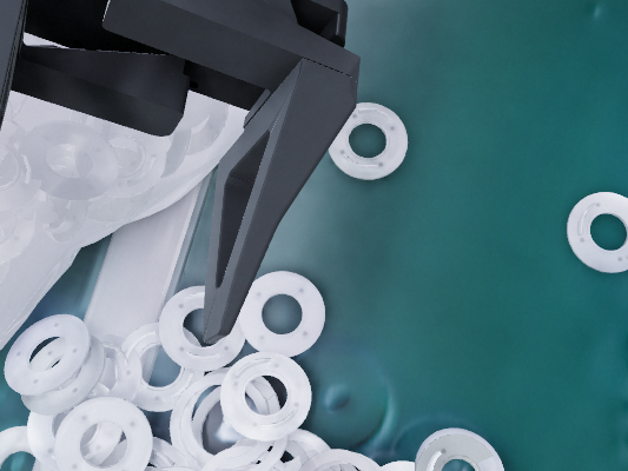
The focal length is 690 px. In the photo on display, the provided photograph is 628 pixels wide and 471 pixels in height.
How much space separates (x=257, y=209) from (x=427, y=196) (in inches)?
8.61

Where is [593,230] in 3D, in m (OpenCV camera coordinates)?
(0.157, -0.003, 0.387)

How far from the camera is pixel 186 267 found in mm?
378

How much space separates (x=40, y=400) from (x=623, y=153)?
0.342m

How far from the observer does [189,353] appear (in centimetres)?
35.0

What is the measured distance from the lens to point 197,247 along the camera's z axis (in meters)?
0.381

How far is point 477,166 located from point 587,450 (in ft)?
0.535

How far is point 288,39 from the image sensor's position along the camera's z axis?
194 millimetres

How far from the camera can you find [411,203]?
1.275 feet

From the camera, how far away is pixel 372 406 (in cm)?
36.5

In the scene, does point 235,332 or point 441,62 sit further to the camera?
point 441,62

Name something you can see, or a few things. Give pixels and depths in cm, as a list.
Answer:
- flanged disc (489, 464): 35.1 cm

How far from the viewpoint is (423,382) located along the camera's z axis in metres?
0.368

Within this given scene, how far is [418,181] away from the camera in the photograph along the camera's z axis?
1.284 ft

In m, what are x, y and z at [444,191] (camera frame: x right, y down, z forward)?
(0.074, -0.025, 0.390)

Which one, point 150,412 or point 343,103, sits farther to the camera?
point 150,412

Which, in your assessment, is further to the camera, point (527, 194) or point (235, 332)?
point (527, 194)

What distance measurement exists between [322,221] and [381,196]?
3.6 centimetres
